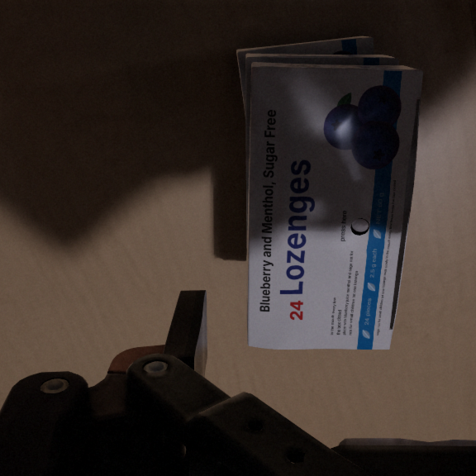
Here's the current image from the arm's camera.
Where along the depth axis is the small white box near 347,245, counting from the camera?

231 mm

Not the length, the width: how wide is the small white box near 347,245?

68 mm

How long would the small white box near 347,245 be if I held it up to a ruler?

119 mm

